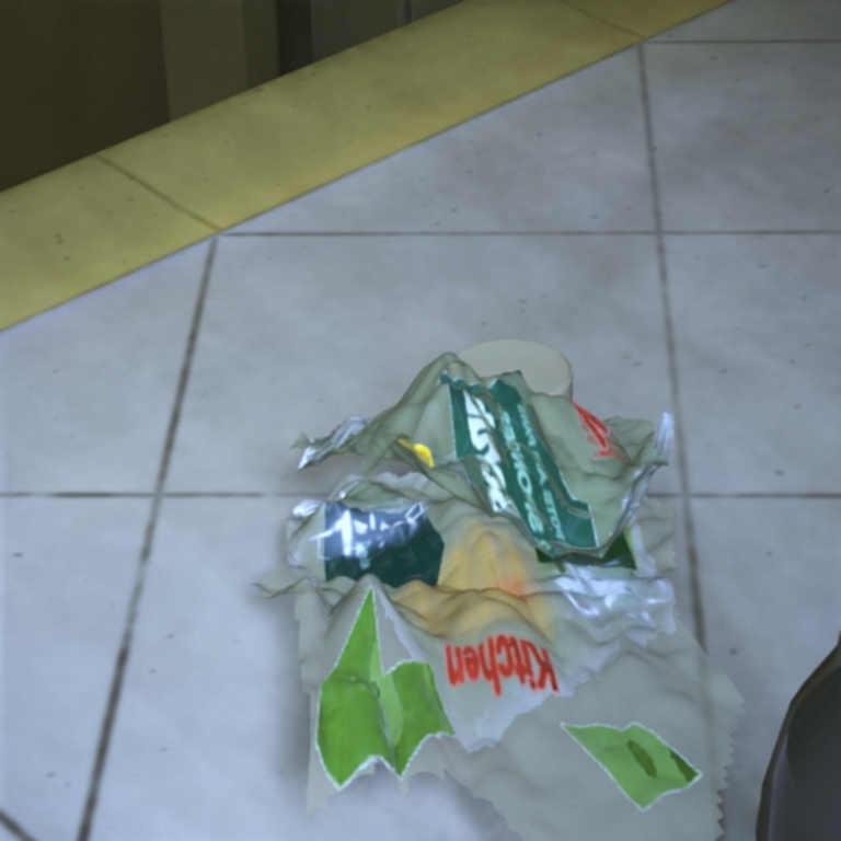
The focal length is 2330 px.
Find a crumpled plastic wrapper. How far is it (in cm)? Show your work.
Location: (475, 577)
Edges: (271, 571), (677, 618)
Apparent span = sqrt((677 - 271)^2 + (618 - 571)^2) = 409 px
Physical span ≈ 7.6 cm
Distance = focal length * physical span / apparent span = 2330 * 7.6 / 409 = 43.3 cm
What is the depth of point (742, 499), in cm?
47.3
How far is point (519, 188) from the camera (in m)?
0.58
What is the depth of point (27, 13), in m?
2.21
